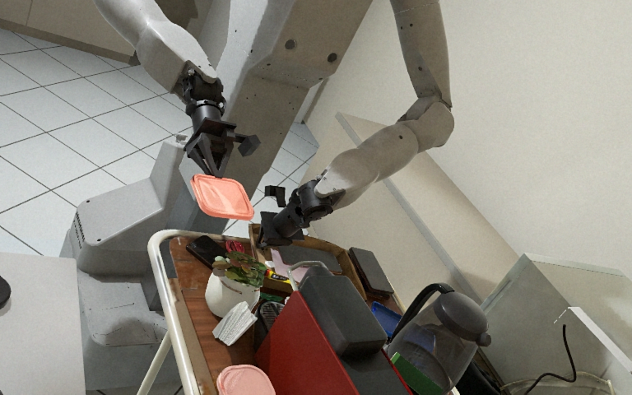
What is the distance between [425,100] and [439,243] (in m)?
0.90

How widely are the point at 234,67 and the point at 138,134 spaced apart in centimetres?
176.8

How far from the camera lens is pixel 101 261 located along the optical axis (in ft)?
5.67

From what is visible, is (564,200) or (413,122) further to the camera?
(564,200)

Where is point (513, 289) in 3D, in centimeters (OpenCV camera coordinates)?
(55.0, 25.6, 161.9)

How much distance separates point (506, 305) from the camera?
1628 millimetres

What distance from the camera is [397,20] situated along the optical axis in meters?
1.43

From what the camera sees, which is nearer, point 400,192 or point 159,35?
point 159,35

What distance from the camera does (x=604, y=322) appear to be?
1477mm

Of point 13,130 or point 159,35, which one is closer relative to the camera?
point 159,35

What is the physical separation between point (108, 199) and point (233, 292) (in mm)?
893

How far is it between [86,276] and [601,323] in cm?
143.1

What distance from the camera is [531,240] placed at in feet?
8.10

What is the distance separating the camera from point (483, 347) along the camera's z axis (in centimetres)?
167.0

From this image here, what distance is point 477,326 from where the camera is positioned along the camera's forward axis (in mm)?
1075

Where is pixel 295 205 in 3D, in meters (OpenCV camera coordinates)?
(-0.045, 0.017, 1.247)

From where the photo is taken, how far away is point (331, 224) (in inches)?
111.34
